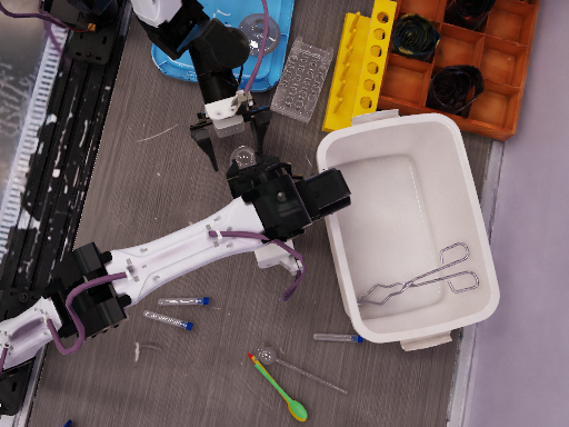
The direct distance between the clear labware near (265, 351) and the capped test tube near (340, 338) works out to 5.3 inches.
In camera coordinates, the dark rolled cloth near (413, 26) has a depth of 42.8 inches.
From the lens, pixel (162, 249) is about 26.0 inches away.
The photo places the yellow test tube rack near (345, 98) at a depth of 43.3 inches.
The z-distance from the camera to the clear test tube rack near (289, 82) is 42.3 inches.
